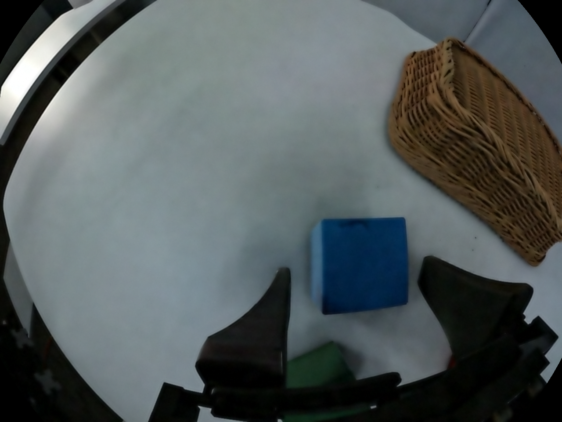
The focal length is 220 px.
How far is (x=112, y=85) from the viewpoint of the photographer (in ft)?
0.67

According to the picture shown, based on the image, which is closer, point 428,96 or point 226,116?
point 428,96

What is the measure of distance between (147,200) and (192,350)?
0.429ft

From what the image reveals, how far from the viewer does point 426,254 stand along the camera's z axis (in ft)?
0.50

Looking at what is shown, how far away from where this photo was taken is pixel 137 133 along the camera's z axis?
182 mm

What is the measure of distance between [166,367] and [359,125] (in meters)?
0.27

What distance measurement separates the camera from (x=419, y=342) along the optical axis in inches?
5.34

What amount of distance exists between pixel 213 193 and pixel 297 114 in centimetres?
10.0

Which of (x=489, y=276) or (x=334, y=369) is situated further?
(x=489, y=276)

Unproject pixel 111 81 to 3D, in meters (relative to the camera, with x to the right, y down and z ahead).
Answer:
(-0.244, -0.186, 0.208)

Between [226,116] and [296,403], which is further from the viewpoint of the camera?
[226,116]

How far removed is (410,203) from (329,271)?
0.357ft

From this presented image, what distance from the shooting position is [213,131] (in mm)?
179

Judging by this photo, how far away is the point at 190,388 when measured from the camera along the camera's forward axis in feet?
0.43

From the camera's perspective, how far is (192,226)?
0.527 ft

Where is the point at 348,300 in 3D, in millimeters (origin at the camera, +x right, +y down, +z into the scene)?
(34, 45, 101)

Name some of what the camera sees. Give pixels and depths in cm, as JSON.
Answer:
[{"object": "blue cube", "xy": [363, 274], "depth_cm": 10.3}, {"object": "brown wicker basket", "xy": [471, 111], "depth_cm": 11.5}]

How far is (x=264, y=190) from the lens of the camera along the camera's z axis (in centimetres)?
16.6
